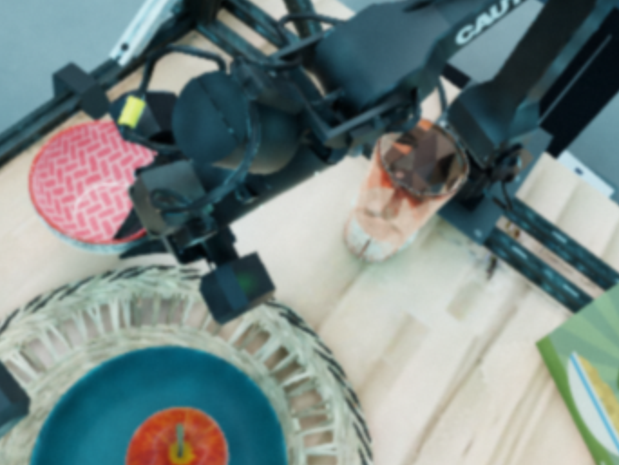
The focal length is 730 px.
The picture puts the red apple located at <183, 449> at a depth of 22.0 inches.
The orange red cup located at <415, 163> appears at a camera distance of 28.5 inches.
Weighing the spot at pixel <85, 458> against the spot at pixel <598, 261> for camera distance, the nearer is the spot at pixel <85, 458>.
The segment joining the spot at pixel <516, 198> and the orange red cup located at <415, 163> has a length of 7.2 inches.
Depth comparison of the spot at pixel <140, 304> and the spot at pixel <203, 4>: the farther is the spot at pixel <203, 4>.
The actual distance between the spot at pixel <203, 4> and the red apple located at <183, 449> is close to 20.0 inches.
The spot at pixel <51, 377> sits 25.1 inches from the camera.
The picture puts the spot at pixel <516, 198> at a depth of 33.1 inches.
